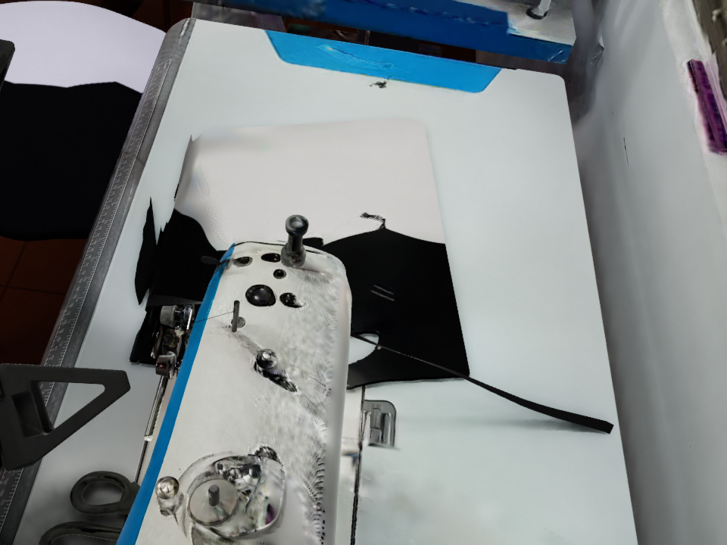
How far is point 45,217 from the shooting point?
1120 millimetres

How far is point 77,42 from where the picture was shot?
1.221 meters

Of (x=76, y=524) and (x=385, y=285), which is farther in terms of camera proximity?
(x=385, y=285)

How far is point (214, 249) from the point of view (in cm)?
80.2

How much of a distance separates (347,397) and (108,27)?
85.1 cm

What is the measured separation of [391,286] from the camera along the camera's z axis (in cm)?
80.6

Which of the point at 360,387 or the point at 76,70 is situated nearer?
the point at 360,387

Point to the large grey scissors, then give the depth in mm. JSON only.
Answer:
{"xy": [121, 508], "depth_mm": 617}

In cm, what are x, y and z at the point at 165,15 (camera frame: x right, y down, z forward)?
(-52.9, -68.7, 214.5)

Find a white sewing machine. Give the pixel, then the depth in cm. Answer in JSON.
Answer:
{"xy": [260, 378], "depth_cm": 46.7}

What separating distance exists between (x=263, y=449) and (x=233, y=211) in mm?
438

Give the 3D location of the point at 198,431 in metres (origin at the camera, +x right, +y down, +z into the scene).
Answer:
(-0.091, 0.088, 0.442)

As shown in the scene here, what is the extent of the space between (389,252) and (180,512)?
462 mm

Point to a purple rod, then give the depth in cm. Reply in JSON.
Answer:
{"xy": [716, 129], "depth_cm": 83.1}

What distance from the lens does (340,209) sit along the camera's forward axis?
2.833 ft

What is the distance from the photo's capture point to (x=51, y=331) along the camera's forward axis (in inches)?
63.33

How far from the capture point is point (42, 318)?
1625 millimetres

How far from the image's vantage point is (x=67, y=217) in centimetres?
112.4

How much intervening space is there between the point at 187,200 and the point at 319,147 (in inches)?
6.73

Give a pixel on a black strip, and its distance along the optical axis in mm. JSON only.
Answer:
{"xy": [586, 421], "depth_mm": 734}

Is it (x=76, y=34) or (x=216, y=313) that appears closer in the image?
(x=216, y=313)
